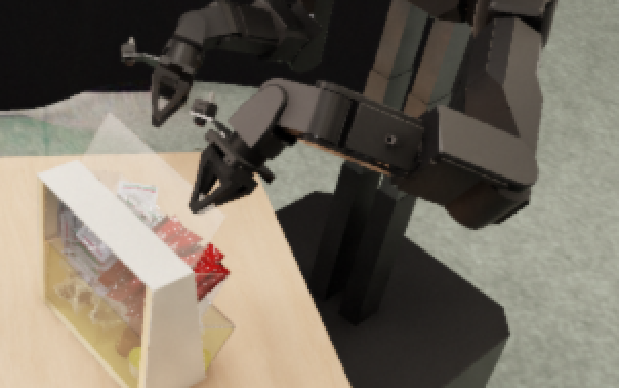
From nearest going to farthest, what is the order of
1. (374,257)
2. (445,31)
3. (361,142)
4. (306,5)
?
(361,142) → (445,31) → (306,5) → (374,257)

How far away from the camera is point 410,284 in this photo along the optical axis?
7.969ft

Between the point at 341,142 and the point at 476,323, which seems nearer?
the point at 341,142

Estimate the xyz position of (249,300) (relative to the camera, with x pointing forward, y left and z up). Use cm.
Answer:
(170.0, 9.8, -17.2)

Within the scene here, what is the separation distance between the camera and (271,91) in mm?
1316

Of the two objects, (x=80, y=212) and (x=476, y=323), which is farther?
(x=476, y=323)

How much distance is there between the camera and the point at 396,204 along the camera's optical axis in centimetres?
207.7

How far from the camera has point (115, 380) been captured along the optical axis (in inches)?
59.33

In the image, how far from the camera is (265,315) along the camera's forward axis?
1.68 meters

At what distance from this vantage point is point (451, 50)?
189.2 cm

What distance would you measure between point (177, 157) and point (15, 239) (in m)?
0.38

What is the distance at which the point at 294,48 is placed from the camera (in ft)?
6.78

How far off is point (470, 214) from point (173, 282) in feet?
1.32

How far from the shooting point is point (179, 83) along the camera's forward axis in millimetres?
1837

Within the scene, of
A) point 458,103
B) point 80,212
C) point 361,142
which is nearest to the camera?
point 361,142

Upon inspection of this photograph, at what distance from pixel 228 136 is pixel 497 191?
35.2cm

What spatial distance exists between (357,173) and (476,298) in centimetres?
51.4

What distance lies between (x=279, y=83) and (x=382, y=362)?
3.391 feet

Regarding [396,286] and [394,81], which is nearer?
[394,81]

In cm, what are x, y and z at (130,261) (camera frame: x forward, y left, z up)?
(135.1, 23.1, -8.7)

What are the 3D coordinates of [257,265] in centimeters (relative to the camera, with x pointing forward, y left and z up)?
(177.0, 8.8, -12.1)

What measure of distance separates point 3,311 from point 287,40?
77.6 cm

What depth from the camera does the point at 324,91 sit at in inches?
50.92
